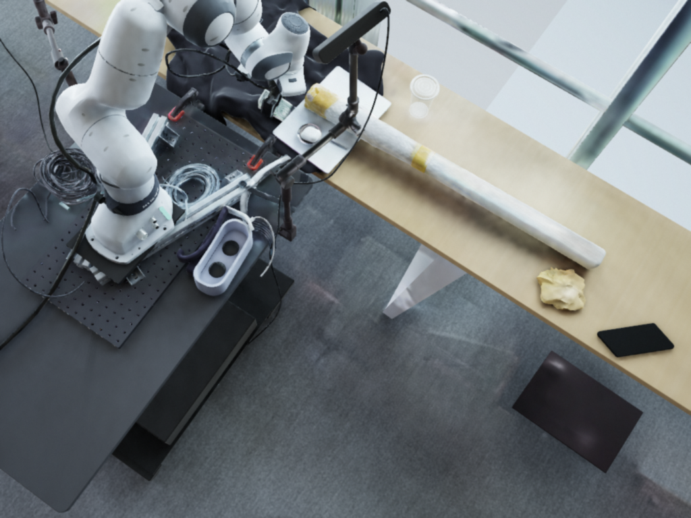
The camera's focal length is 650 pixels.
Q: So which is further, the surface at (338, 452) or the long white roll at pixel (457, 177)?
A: surface at (338, 452)
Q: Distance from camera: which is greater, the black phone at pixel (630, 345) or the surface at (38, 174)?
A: surface at (38, 174)
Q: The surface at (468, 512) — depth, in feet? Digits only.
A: 7.1
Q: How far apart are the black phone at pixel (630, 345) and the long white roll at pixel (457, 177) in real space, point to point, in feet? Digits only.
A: 2.0
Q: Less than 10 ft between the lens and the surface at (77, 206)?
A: yes
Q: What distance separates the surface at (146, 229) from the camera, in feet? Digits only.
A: 5.1
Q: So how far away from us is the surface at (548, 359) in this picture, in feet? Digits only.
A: 7.7
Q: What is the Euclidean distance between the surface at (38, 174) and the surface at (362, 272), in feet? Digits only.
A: 4.3
